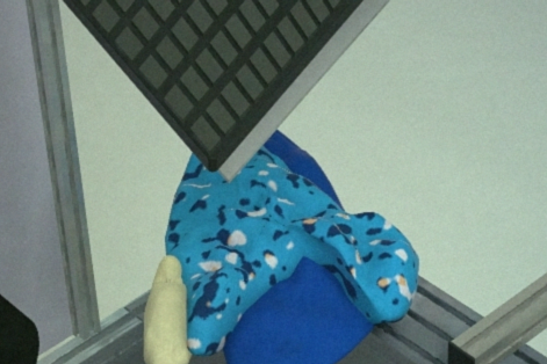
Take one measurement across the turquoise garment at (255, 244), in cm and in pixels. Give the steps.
True size ≈ 19.5 cm
Edge pixels: (177, 258), (387, 221)
Size in pixels = √((387 − 177)² + (258 − 221)²) = 213 px
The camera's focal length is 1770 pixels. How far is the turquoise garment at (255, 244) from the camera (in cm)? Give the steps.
Depth = focal length × true size ÷ size in pixels = 1770 × 19.5 ÷ 213 = 162.0 cm
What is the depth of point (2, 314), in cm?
97.7
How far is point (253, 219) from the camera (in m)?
1.604
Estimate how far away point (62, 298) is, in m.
1.566
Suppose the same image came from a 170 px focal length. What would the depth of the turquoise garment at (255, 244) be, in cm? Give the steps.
Depth = focal length × true size ÷ size in pixels = 170 × 19.5 ÷ 213 = 15.6 cm
